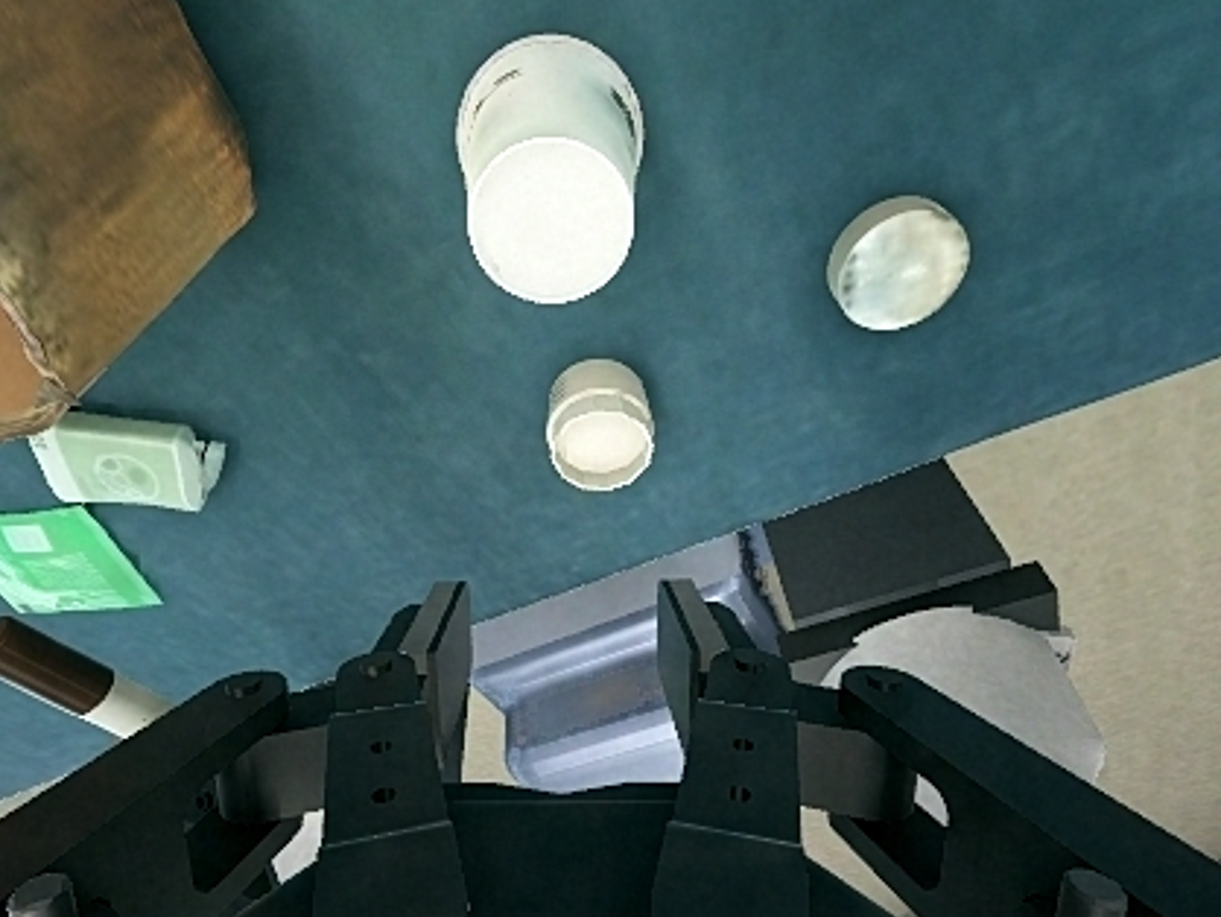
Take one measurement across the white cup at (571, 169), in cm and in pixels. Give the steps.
True size ~ 5.8 cm
Edges: (461, 169), (636, 169)
Size in pixels = 636 - 461 = 175 px
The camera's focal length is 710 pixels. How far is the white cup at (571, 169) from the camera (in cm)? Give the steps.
Distance = focal length * true size / size in pixels = 710 * 5.8 / 175 = 23.5 cm
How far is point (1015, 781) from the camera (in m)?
0.082
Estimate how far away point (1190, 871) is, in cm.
6.9
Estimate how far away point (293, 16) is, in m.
0.256
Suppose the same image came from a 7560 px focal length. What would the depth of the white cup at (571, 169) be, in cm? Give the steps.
Distance = focal length * true size / size in pixels = 7560 * 5.8 / 175 = 250.6 cm
